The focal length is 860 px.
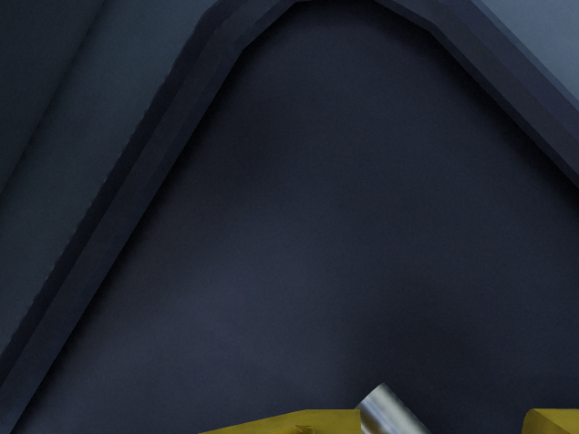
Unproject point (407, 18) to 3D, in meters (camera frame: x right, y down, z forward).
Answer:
(0.014, -0.024, 0.100)

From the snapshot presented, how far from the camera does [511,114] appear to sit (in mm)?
98

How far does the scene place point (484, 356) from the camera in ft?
0.35

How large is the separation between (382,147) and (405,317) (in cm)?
2.2

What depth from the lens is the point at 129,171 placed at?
0.11m

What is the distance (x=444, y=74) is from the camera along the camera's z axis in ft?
0.34

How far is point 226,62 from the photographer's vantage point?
10.5cm

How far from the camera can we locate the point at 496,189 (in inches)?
4.09

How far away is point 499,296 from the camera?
10.6 centimetres

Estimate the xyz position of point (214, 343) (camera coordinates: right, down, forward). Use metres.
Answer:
(-0.010, 0.017, 0.116)

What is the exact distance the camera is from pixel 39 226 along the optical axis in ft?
0.70

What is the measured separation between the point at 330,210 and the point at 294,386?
24 mm

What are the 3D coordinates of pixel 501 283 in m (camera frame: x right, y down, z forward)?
(0.026, 0.008, 0.106)

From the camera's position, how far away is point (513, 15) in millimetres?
179
